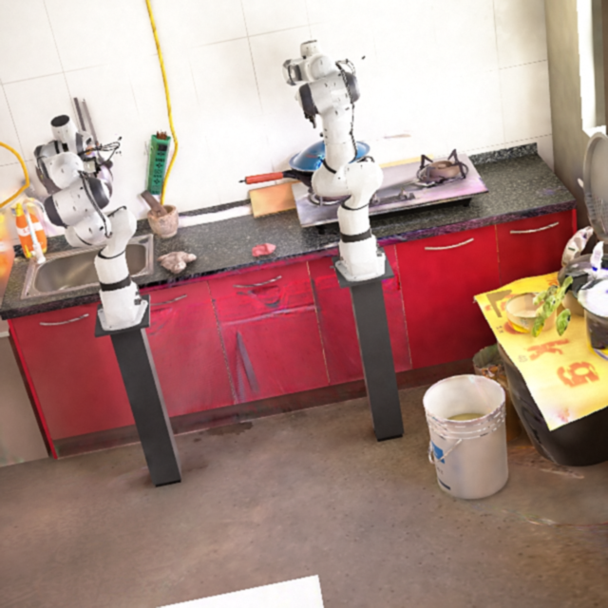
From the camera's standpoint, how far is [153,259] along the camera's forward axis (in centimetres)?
453.3

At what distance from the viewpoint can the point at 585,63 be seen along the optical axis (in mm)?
4252

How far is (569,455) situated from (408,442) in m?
0.649

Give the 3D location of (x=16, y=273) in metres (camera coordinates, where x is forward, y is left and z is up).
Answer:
(4.635, 1.186, 0.127)

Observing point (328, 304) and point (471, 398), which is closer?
point (471, 398)

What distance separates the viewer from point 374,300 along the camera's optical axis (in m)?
4.165

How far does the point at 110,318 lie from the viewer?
4042mm

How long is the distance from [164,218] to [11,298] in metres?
0.693

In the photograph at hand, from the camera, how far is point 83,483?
4565 mm

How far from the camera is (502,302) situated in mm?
4234

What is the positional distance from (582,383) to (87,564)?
1.895 m

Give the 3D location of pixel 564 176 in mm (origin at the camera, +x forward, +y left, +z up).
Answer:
(4745, -1102, 540)

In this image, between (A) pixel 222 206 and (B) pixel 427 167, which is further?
(A) pixel 222 206

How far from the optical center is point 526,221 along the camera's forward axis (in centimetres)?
444.5

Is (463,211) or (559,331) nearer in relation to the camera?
(559,331)

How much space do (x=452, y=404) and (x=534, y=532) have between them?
1.875ft

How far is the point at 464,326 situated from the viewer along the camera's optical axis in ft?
15.240

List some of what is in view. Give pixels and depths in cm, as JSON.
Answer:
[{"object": "white bucket", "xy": [463, 469], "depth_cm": 402.3}]
